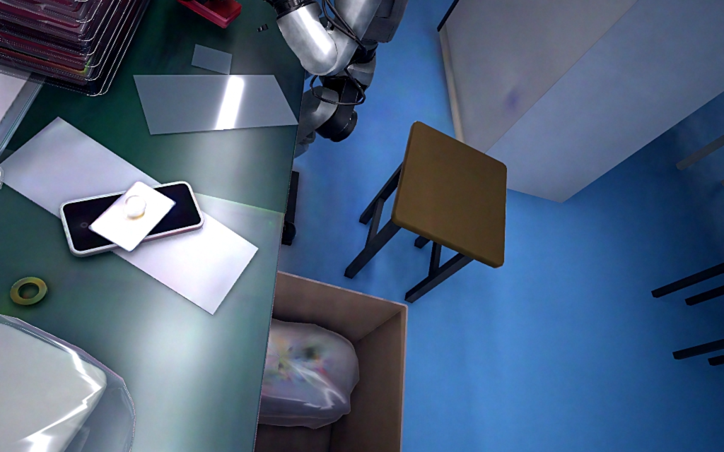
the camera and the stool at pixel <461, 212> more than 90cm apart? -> yes
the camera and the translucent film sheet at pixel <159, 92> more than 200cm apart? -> no
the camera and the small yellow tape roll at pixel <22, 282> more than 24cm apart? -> yes
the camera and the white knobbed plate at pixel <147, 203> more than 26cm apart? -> yes
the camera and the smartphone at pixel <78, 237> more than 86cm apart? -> no
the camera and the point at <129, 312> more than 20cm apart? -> yes
